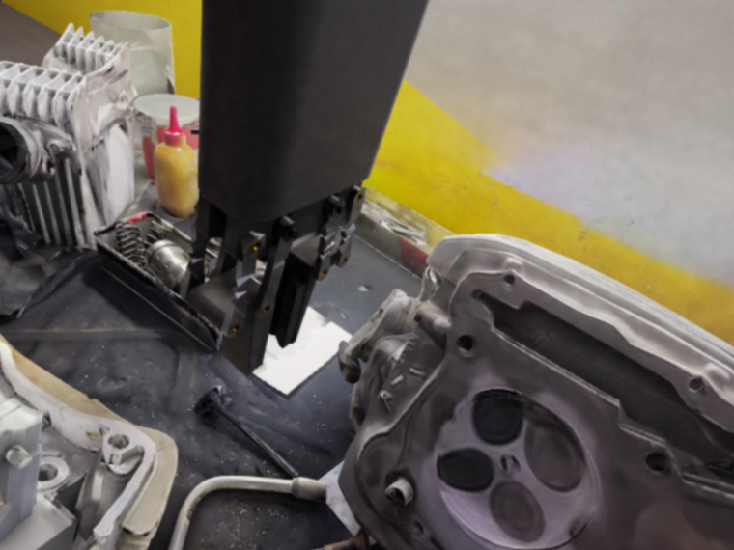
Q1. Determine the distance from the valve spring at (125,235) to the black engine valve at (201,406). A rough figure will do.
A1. approx. 8 in

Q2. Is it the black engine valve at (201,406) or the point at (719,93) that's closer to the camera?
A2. the black engine valve at (201,406)

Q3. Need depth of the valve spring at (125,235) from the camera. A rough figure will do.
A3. approx. 18 in

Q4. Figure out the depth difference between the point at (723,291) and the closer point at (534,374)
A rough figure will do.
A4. approx. 8 in

